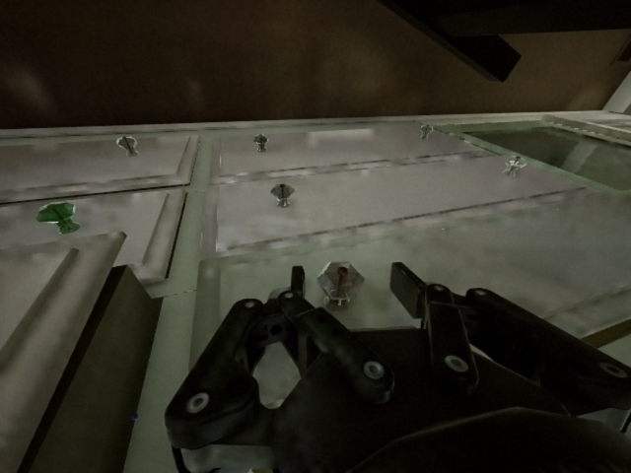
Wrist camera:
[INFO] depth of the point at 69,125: 58.1 centimetres
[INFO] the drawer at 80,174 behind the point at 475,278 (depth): 17.7 centimetres
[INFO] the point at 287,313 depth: 10.5 centimetres
